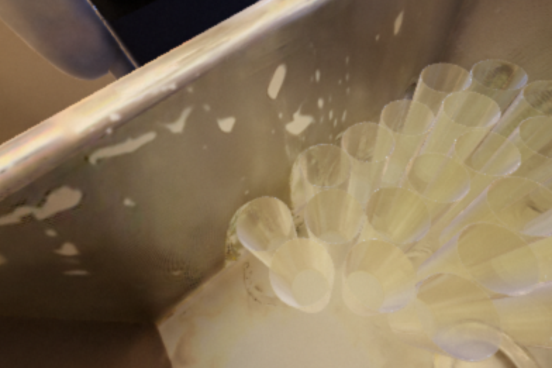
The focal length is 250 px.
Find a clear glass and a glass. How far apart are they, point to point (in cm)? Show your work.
Clear glass: pixel (456, 320), depth ≈ 26.8 cm
Glass: pixel (493, 257), depth ≈ 27.3 cm
Offset in the image plane ≈ 7.8 cm
Depth offset = 27.3 - 26.8 = 0.5 cm
Distance = √(offset in the image plane² + depth offset²) = √(7.8² + 0.5²) = 7.8 cm
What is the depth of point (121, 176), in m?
0.192
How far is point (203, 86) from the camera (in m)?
0.187
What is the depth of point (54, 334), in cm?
23.0
